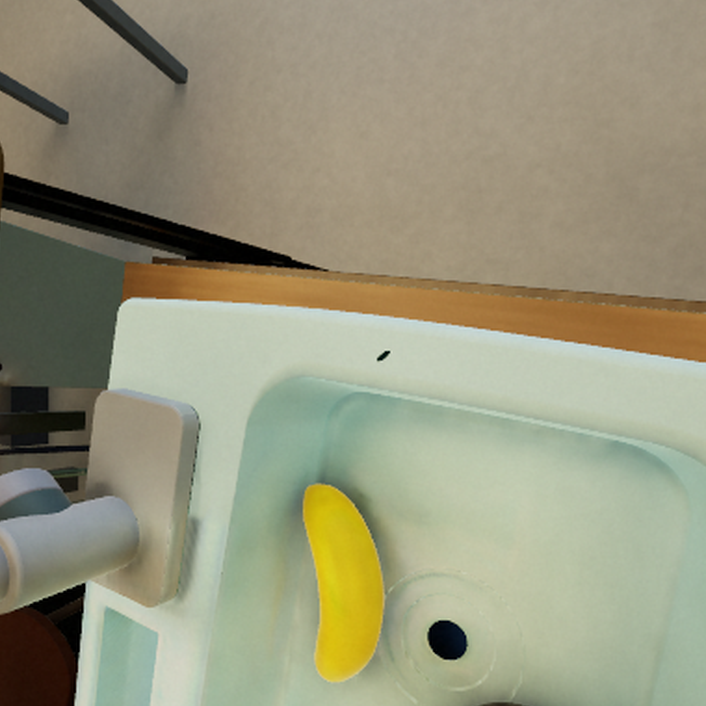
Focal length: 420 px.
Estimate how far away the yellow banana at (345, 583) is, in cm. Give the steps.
Real size: about 7.8 cm
Edge pixels: (338, 490), (353, 675)
Size in the image = sqrt((353 - 338)^2 + (675 - 490)^2) = 186 px
Distance from the camera = focal length * real size / size in the image = 420 * 7.8 / 186 = 17.6 cm
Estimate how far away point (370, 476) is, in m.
0.201
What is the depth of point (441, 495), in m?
0.188
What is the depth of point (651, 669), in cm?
15.9
